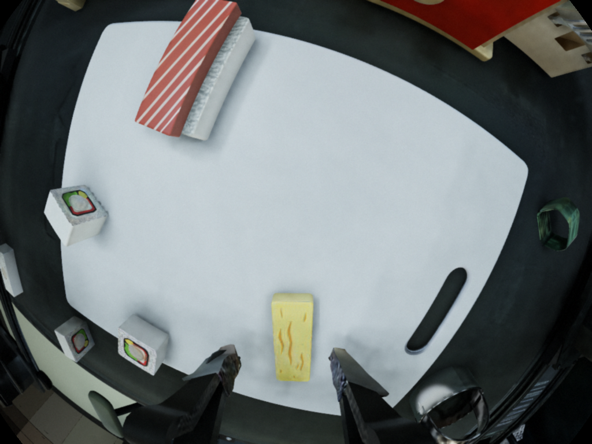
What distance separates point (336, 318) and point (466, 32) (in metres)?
0.209

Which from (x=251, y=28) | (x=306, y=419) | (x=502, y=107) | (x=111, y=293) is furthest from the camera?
(x=306, y=419)

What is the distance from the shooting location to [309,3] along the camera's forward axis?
11.2 cm

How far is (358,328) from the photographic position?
15.6 centimetres

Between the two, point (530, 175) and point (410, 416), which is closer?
point (530, 175)

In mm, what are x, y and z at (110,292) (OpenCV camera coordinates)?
(-159, 60, 160)

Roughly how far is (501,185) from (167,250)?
9.41 inches

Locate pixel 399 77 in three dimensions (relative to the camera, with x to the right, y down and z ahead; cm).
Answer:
(6.4, -9.0, 12.3)

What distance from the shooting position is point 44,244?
0.161 m

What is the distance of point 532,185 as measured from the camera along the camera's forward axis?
0.433 ft

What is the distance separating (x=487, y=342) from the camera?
16.7 cm

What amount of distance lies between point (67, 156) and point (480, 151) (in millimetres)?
315

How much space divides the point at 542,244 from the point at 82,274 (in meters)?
0.423

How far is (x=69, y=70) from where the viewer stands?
4.75 inches

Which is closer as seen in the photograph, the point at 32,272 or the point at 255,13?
the point at 255,13

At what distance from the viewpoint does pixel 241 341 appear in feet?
0.532

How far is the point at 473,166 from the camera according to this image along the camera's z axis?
12.7 cm

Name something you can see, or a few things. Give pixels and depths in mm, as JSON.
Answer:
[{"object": "metal container", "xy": [424, 401], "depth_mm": 159}, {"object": "white block", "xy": [69, 206], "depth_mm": 112}]
